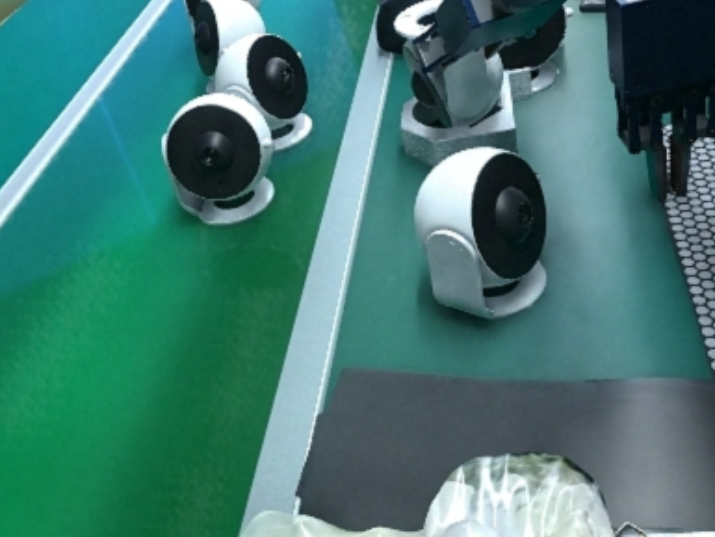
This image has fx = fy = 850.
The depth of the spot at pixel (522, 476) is 52.5 cm.
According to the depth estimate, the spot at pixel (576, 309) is 69.4 cm from the camera.
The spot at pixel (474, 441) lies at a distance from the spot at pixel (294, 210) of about 35.9 cm.
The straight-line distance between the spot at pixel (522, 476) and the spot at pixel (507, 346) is 16.7 cm.
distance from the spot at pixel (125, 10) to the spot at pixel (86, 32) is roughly 9.0 cm
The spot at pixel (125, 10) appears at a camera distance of 147.8 cm.
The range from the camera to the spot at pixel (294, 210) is 88.4 cm.
